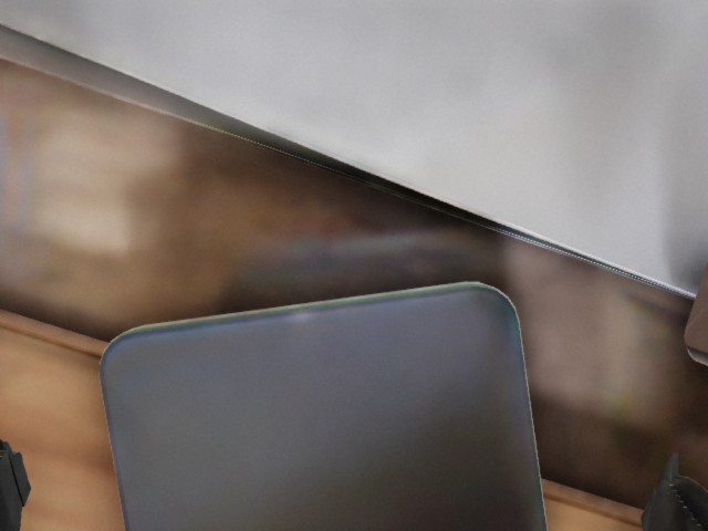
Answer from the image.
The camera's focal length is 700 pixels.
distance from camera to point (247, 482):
0.127 metres
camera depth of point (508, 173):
0.133 metres
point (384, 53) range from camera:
0.133 metres
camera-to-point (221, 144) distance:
0.145 metres
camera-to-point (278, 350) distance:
0.126 metres
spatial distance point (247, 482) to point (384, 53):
0.085 metres
